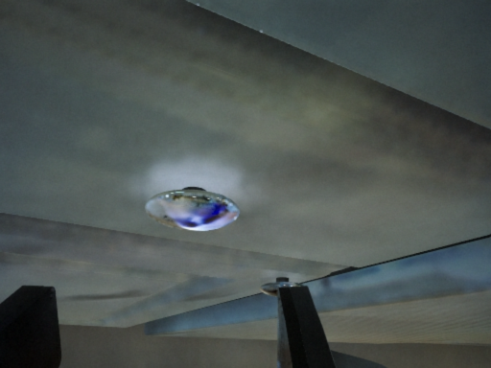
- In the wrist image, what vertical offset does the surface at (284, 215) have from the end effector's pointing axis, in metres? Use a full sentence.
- On the wrist cam picture, the surface at (284, 215) is away from where the fingers aim, vertically, by 0.010m up.
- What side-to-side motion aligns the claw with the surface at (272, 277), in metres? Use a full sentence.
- To line the gripper up with the surface at (272, 277), it needs to move 0.038m to the right.
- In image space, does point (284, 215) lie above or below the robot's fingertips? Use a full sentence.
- Point (284, 215) appears above the robot's fingertips in the picture.
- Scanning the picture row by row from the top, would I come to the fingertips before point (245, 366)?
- Yes.
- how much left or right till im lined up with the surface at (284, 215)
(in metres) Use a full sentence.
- Laterally, the surface at (284, 215) lies away from the gripper tips by 0.035m to the right.
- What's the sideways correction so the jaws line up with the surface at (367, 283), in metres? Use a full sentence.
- To line the gripper up with the surface at (367, 283), it needs to move 0.107m to the right.
